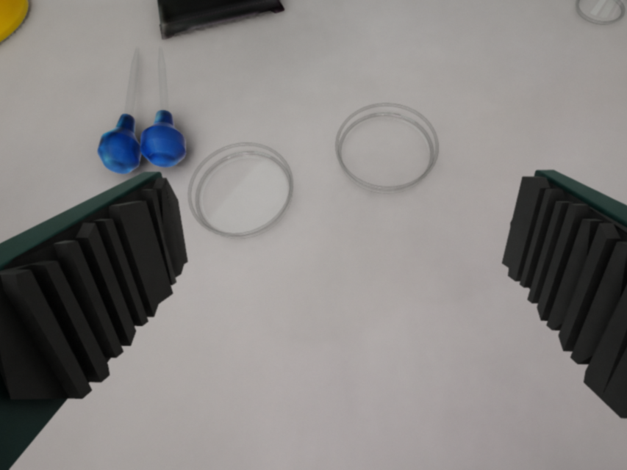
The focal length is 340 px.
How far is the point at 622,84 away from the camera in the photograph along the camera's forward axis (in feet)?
0.971

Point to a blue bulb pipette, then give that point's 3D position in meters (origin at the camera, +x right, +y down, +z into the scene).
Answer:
[162,146], at (-0.122, -0.072, 0.287)

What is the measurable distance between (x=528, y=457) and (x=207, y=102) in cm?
38.0

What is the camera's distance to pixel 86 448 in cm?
23.8

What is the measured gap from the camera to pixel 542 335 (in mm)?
229

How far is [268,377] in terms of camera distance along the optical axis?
24.1cm

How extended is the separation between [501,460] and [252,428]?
0.160 metres

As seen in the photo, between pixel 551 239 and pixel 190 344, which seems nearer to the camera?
pixel 551 239

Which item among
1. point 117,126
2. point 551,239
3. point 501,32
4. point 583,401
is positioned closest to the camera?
point 551,239

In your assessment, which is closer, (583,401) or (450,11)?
(583,401)

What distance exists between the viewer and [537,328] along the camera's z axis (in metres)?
0.231

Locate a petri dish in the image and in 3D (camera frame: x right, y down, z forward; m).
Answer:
(392, 142), at (0.070, -0.081, 0.298)

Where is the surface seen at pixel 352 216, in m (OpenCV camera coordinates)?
(0.033, -0.015, 0.278)

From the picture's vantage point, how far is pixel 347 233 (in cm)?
27.3

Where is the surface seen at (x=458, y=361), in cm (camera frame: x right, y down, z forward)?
(10.1, 8.8, 23.0)

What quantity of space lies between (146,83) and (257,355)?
0.290 metres

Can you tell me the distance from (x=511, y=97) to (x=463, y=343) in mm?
228

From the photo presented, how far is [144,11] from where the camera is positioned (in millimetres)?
395

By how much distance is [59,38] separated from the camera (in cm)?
39.1
